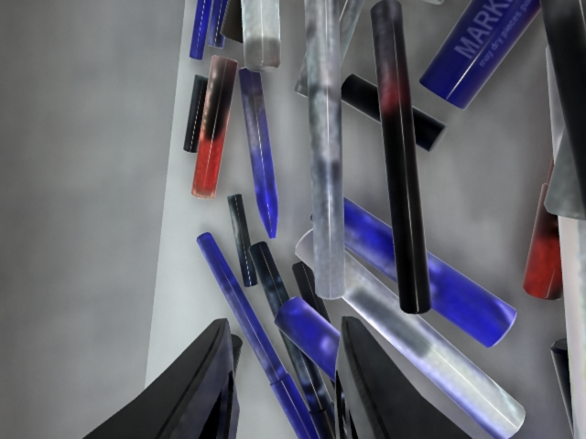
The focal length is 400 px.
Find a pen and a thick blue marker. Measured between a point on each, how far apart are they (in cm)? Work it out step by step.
Pen: pixel (310, 329), depth ≈ 16.3 cm
Thick blue marker: pixel (472, 57), depth ≈ 12.1 cm
Difference across the image ≈ 10.5 cm
Depth difference = 16.3 - 12.1 = 4.2 cm
Total distance = sqrt(difference across the image^2 + depth difference^2) = sqrt(10.5^2 + 4.2^2) = 11.3 cm
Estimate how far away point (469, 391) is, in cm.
14.4
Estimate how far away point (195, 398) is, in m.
0.064
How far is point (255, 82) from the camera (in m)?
0.176
